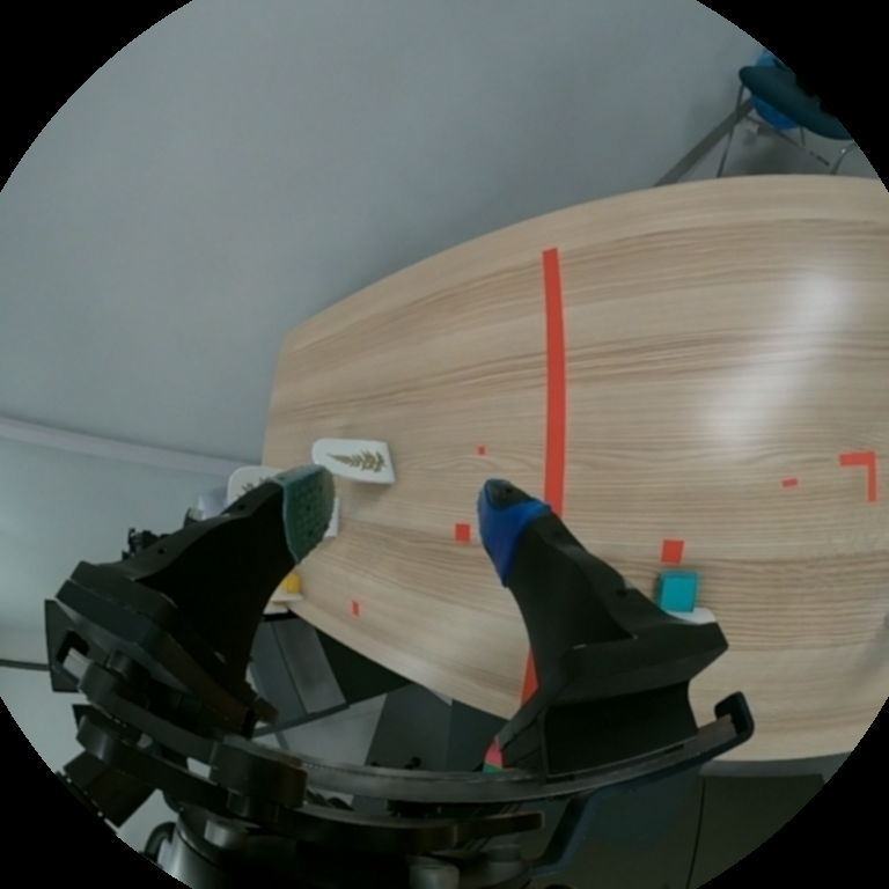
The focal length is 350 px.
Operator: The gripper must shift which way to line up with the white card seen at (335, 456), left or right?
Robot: Left.
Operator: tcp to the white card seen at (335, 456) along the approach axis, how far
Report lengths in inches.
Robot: About 9.0in.
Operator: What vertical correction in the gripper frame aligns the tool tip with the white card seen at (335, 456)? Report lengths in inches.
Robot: 5.8in down.
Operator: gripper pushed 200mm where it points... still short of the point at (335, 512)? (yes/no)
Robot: Yes.
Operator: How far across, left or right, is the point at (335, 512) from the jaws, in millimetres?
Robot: 158mm to the left.
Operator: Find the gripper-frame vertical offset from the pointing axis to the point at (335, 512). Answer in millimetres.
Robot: 285mm down.
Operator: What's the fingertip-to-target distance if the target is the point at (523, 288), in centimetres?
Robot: About 33.7cm.
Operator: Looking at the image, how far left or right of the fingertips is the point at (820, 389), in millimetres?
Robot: 331mm to the right.
